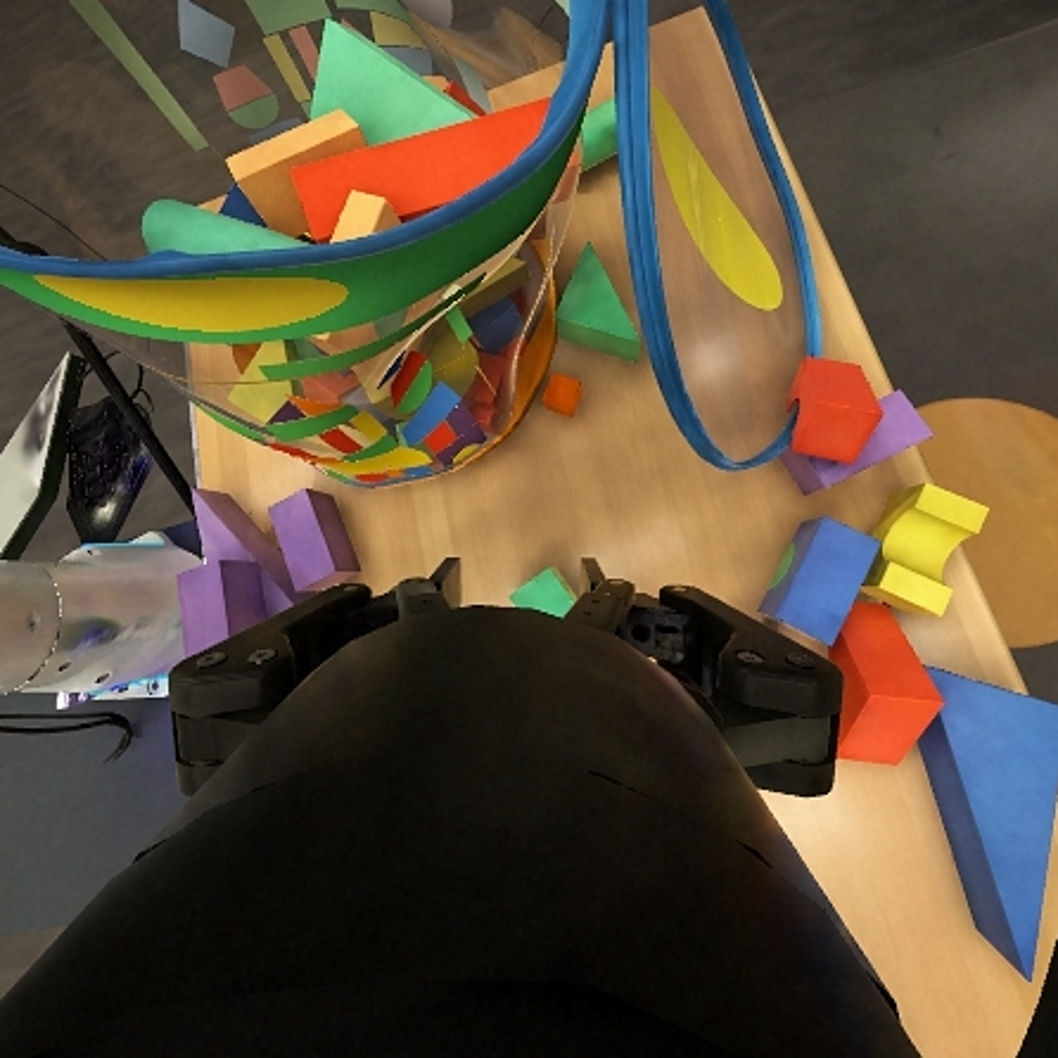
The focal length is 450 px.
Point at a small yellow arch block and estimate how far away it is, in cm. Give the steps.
Pixel: (940, 520)
Edges: (893, 606), (944, 491)
Size in pixels = √((944 − 893)² + (606 − 491)²) = 126 px
Physical size ≈ 8.2 cm
Depth = focal length × physical size ÷ size in pixels = 450 × 8.2 ÷ 126 = 29.3 cm
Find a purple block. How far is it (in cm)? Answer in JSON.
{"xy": [314, 549], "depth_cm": 35.8}
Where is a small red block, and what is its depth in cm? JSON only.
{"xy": [829, 416], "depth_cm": 27.6}
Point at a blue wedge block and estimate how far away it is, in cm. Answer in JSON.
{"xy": [971, 746], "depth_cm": 26.4}
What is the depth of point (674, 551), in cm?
34.6
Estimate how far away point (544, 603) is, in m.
0.320
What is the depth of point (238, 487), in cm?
42.4
